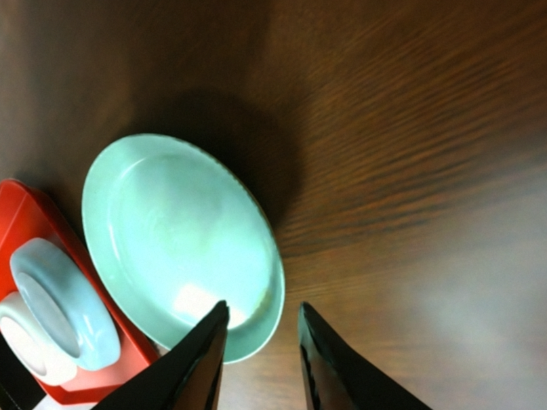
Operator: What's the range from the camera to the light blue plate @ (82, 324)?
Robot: 7.3 in.
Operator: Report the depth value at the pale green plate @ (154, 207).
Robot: That's 6.5 in.
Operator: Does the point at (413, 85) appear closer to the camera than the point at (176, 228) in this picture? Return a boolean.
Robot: true
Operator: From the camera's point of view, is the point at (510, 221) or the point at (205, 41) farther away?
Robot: Looks like the point at (205, 41).
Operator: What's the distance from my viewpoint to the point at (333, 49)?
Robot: The camera is 4.2 in from the point at (333, 49).
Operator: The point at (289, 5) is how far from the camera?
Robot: That's 4.3 in.
